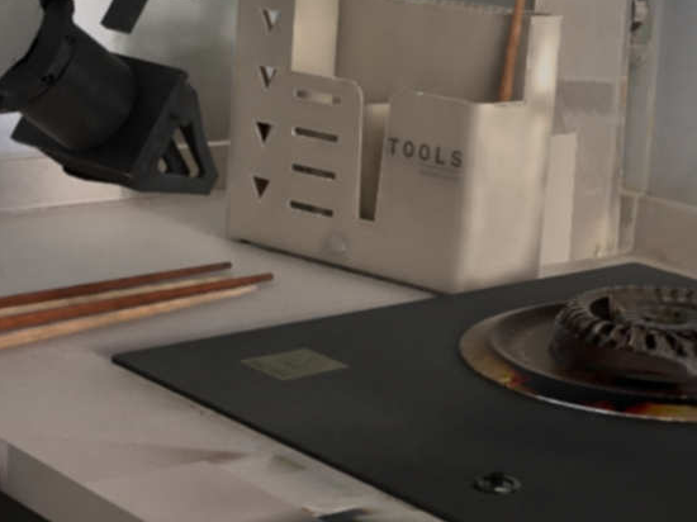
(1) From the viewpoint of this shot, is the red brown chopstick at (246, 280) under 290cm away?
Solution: Yes.
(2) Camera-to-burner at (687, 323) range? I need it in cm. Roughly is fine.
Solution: 108
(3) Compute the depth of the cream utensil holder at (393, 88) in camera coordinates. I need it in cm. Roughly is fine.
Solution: 130
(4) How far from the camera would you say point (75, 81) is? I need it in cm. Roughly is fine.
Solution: 105
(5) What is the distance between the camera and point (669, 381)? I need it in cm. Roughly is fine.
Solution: 103
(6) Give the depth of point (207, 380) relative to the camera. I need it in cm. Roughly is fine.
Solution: 103
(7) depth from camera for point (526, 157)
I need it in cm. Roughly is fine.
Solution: 124
